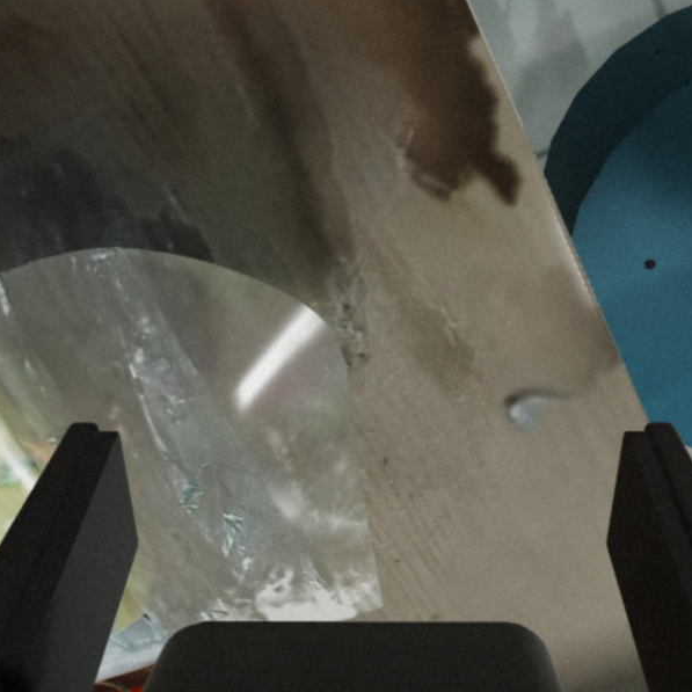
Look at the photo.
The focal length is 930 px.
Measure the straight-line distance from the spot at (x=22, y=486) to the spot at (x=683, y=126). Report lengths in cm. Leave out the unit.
81.3
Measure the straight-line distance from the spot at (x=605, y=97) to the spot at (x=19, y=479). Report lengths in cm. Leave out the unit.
89.6
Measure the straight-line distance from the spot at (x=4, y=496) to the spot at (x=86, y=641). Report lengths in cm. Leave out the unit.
33.0
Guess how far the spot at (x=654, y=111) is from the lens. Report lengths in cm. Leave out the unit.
97.9
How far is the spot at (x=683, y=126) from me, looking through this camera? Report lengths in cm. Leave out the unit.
98.6
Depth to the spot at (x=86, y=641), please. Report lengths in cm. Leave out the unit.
12.2
